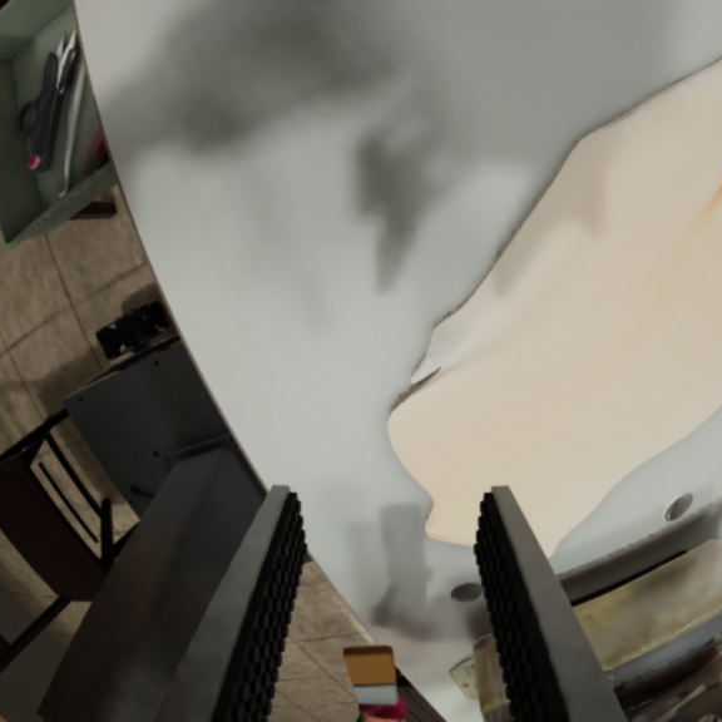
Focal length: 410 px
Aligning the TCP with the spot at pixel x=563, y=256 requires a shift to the right.
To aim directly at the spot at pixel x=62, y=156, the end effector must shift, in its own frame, up.
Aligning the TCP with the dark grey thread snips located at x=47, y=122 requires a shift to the left.
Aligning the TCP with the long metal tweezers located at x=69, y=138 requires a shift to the left.
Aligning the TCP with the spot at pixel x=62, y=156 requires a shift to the left.
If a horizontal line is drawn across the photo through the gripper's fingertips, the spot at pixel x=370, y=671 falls below it.
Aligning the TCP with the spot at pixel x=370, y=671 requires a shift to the left.
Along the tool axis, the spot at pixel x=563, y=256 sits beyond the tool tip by 10.8 centimeters.
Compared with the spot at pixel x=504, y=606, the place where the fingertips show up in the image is higher.
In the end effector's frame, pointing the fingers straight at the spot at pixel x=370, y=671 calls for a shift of 1.1 centimeters to the left and 13.6 centimeters down.
